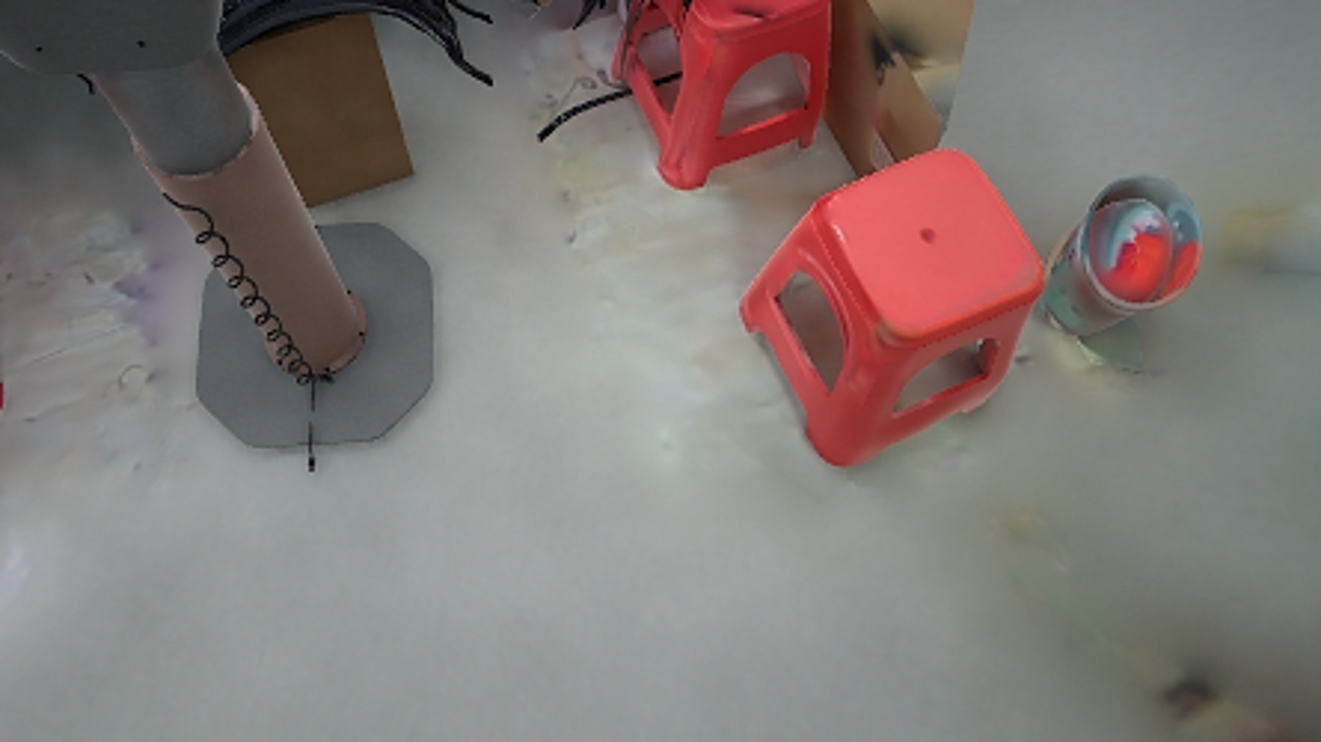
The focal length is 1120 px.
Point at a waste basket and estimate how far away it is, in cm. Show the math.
Location: (1132, 218)
Edges: (1057, 327), (1188, 196)
Size in pixels = √((1188 - 1057)² + (327 - 196)²) = 185 px
True size ≈ 35.2 cm
Distance from the camera = focal length · true size / size in pixels = 1120 · 35.2 / 185 = 213.1 cm
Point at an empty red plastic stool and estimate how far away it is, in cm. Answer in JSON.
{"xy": [930, 295], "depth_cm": 181.4}
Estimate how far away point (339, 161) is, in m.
2.32
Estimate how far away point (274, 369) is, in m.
2.27
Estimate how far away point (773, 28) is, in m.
2.09
